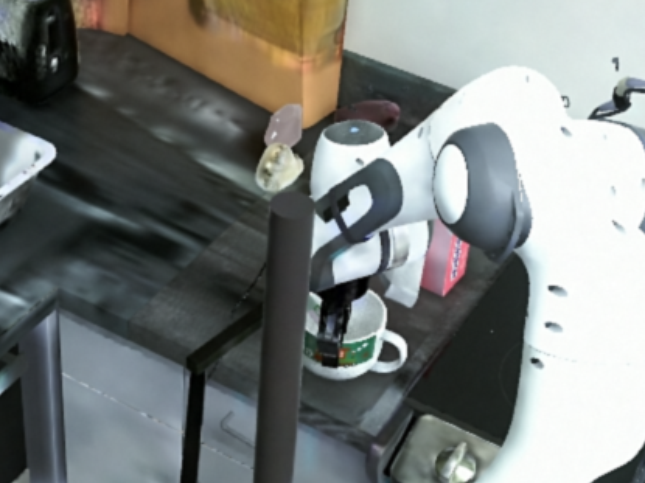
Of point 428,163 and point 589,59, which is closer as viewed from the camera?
point 428,163

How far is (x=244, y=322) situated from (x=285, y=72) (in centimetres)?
59.2

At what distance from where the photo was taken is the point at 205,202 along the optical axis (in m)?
2.164

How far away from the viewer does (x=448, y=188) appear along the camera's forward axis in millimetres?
1182

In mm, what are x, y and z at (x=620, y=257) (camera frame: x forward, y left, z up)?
(1122, -236, -12)

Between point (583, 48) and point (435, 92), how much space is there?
265mm

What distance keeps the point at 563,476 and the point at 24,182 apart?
112.3 centimetres

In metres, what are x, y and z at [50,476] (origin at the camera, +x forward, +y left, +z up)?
(2.297, 0.437, -0.377)

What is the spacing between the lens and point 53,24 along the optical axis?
227.9cm

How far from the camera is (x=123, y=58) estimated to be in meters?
2.467

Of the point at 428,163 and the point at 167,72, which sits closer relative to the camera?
the point at 428,163

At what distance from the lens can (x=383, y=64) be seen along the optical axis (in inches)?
91.54

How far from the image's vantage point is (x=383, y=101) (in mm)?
2325

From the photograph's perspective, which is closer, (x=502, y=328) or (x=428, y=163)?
(x=428, y=163)

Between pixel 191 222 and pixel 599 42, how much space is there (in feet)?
2.187

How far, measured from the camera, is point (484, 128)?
118.7 cm

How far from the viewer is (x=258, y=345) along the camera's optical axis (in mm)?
1927
